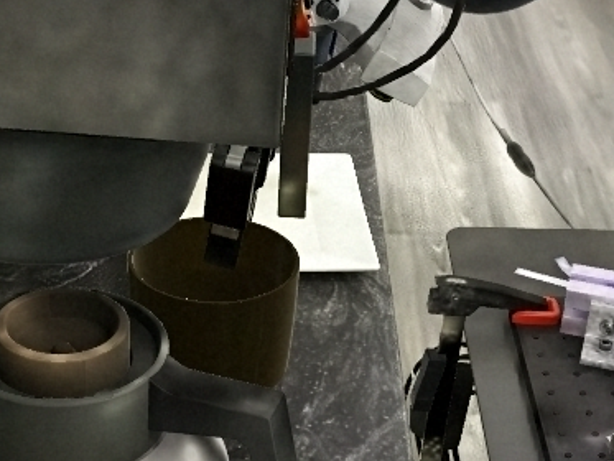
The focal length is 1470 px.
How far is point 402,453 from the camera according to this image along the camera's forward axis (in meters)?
0.904

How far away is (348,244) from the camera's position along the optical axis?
109.6 centimetres

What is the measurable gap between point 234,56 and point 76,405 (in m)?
0.214

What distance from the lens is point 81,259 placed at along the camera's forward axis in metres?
0.588

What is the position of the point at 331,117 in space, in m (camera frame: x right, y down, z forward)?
(0.022, -0.102, 1.324)

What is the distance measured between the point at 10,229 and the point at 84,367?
10.3cm

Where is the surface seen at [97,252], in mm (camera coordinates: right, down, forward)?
(-84, 9, 588)

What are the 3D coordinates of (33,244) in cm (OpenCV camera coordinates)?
(-10.7, 0.5, 57.6)

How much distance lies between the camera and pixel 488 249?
1.361 metres

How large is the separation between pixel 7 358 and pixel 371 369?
1.224 feet

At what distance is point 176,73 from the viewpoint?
1.613 ft

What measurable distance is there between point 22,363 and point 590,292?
65.4 cm

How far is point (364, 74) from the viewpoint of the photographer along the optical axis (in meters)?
0.838

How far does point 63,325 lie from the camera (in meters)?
0.694

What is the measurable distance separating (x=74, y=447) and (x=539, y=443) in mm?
551

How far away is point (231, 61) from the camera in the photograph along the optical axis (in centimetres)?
48.9

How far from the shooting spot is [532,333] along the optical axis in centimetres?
122.3
